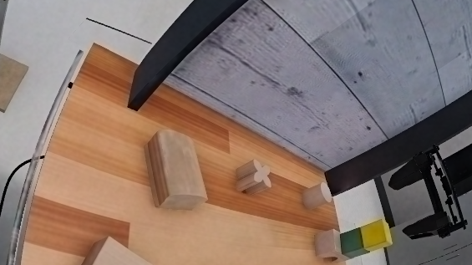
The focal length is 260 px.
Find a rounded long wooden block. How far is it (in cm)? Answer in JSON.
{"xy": [174, 160], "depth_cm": 18.0}
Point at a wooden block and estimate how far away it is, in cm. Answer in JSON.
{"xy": [254, 174], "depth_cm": 23.7}
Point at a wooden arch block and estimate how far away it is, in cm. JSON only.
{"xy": [327, 242], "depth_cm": 28.5}
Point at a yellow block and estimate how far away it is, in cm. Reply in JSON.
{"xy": [374, 240], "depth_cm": 24.9}
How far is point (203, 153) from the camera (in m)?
0.242
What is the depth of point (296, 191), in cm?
32.4
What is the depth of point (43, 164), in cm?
13.8
